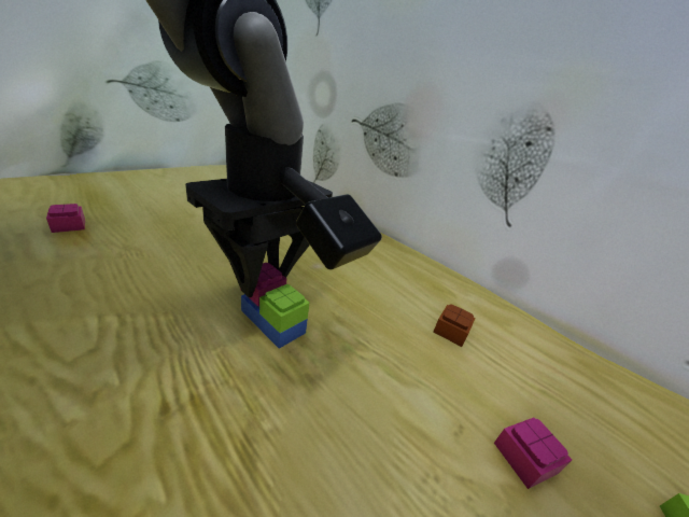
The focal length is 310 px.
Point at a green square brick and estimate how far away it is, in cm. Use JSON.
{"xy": [280, 299], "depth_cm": 26.7}
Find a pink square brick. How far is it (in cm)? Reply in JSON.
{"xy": [543, 458], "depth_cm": 20.2}
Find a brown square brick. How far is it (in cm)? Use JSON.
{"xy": [452, 321], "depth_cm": 31.3}
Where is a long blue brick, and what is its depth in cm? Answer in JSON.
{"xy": [267, 330], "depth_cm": 28.1}
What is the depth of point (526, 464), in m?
0.21
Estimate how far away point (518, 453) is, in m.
0.21
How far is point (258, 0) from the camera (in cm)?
16.1
